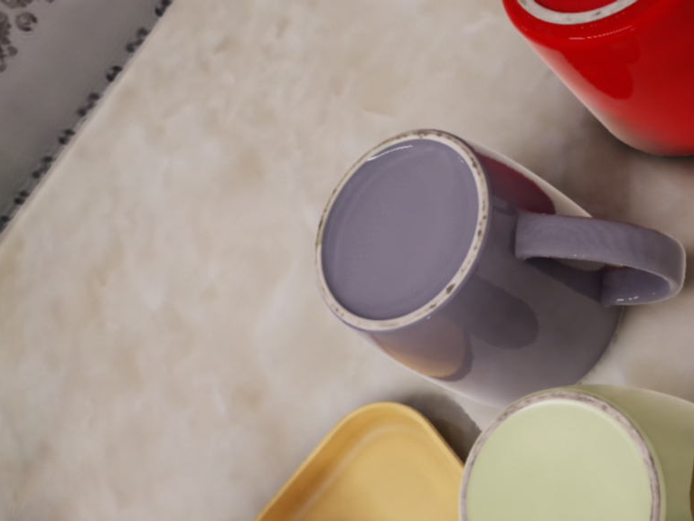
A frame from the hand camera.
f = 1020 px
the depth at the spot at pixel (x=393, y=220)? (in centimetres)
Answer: 35.5 centimetres.
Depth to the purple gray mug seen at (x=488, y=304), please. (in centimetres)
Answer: 33.2 centimetres.
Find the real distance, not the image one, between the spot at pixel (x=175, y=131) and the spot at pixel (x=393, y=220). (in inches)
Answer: 11.0 inches.
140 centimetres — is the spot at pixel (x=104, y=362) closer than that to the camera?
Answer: Yes.
